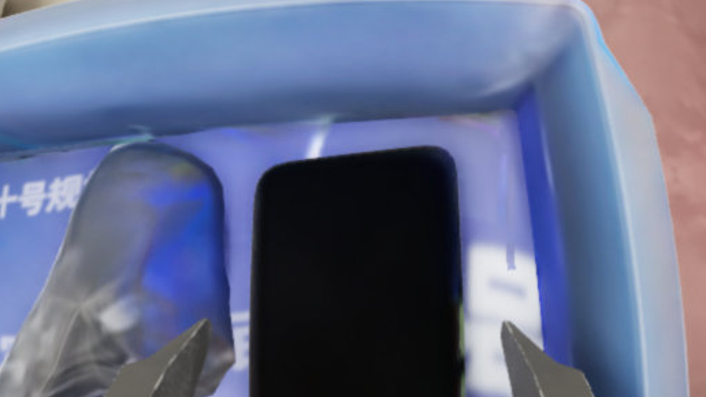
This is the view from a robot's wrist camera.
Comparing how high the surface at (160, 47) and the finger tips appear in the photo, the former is higher.
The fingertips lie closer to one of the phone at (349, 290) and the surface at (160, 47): the phone at (349, 290).
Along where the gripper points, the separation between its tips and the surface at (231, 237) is 4.4 cm.
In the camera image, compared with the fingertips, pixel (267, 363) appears lower.
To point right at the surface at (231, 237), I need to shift 5.0 cm to the left and 0.5 cm up.
